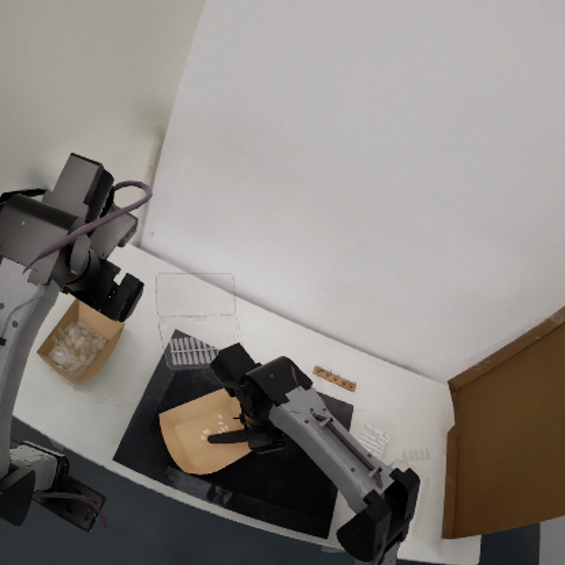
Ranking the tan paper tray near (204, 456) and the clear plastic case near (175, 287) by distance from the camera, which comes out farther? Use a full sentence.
Checking the tan paper tray near (204, 456) against the clear plastic case near (175, 287), the farther from the camera turns out to be the clear plastic case.
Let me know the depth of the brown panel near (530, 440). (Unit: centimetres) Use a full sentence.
The brown panel near (530, 440) appears at a camera distance of 77.4cm.
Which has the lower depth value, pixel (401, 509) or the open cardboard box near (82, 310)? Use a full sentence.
Of pixel (401, 509) and the open cardboard box near (82, 310), the camera is closer to pixel (401, 509).
